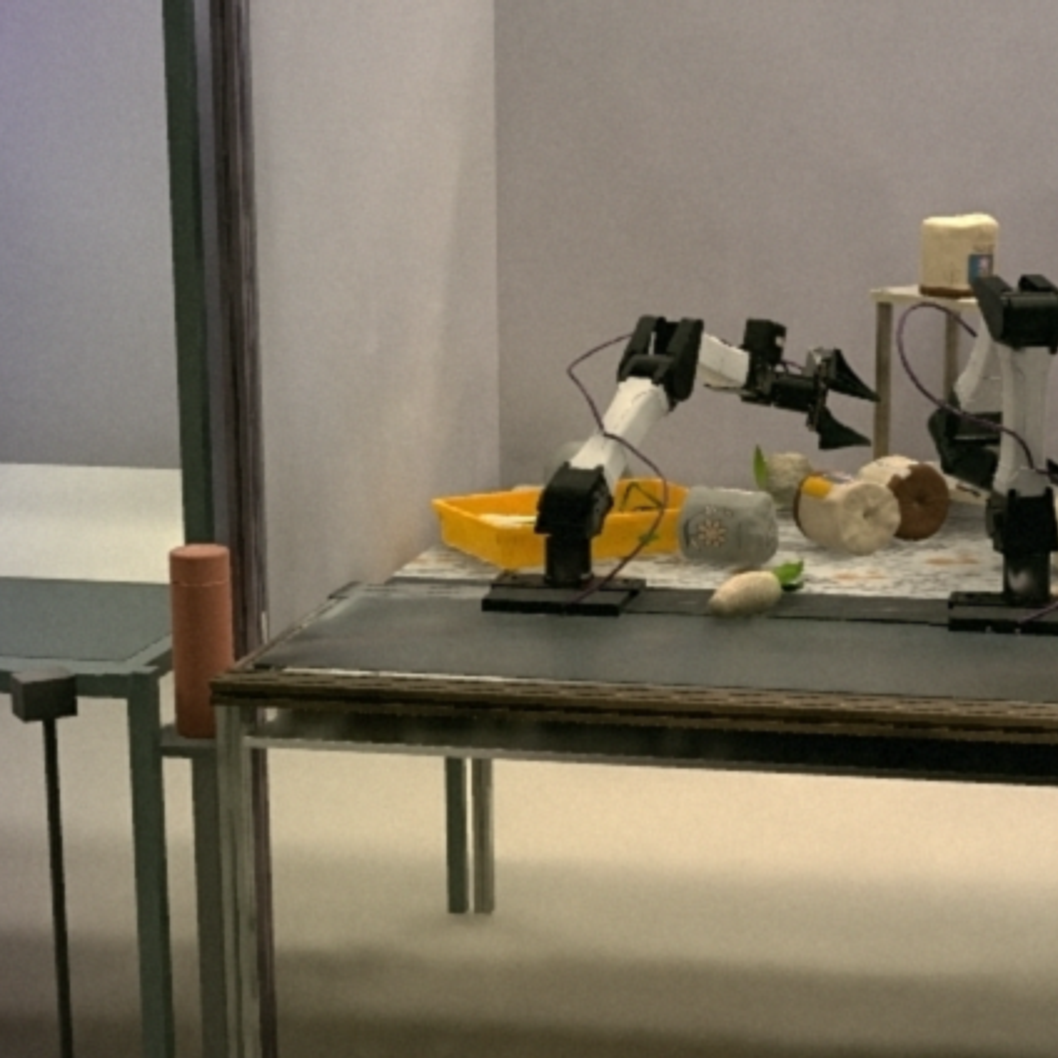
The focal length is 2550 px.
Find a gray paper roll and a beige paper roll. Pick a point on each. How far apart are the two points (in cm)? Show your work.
Gray paper roll: at (739, 537), depth ≈ 355.6 cm
Beige paper roll: at (944, 248), depth ≈ 379.9 cm
Gap in the image plane ≈ 52.1 cm
Depth gap = 379.9 − 355.6 = 24.3 cm
Straight-line distance = √(gap in the image plane² + depth gap²) = √(52.1² + 24.3²) = 57.5 cm
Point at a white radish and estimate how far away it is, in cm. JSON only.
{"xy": [727, 597], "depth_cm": 327.6}
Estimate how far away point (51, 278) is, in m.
4.253
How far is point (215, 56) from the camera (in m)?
3.041
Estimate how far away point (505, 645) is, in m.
3.151
